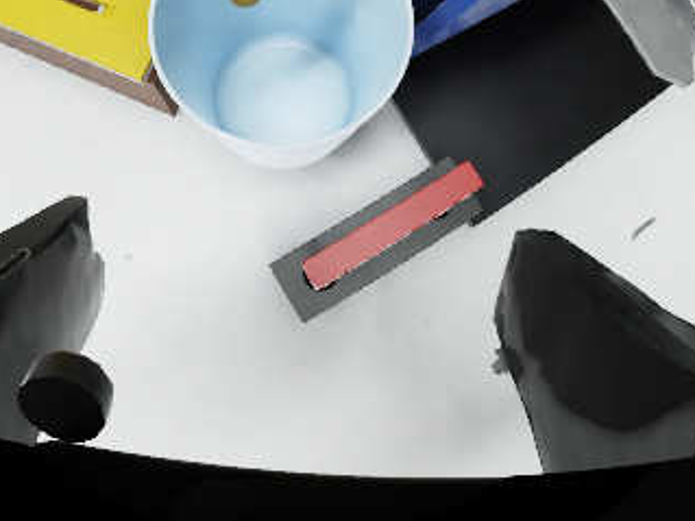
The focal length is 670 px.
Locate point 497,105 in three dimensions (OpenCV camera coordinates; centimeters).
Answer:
(6.1, -6.0, 26.0)

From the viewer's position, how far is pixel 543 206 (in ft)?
0.874

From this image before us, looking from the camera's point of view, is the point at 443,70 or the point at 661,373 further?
the point at 443,70

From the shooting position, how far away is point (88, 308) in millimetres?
114

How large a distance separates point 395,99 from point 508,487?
25.0cm

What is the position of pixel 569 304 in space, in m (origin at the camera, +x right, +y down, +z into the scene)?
(0.034, 0.008, 0.100)

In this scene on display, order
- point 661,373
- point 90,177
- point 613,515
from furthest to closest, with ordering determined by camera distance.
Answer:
point 90,177 → point 661,373 → point 613,515

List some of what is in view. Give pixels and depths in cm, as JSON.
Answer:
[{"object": "red bar", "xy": [332, 260], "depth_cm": 19.4}]

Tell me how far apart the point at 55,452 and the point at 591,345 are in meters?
0.076

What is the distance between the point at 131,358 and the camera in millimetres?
249

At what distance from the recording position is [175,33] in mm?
194

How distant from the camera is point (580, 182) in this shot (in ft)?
0.881

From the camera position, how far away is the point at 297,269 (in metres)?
0.234

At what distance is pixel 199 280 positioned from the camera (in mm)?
253

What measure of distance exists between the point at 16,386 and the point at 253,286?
0.564 ft

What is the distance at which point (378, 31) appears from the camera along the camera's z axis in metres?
0.209

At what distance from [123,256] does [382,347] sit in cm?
10.5

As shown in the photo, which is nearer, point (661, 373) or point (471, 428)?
point (661, 373)
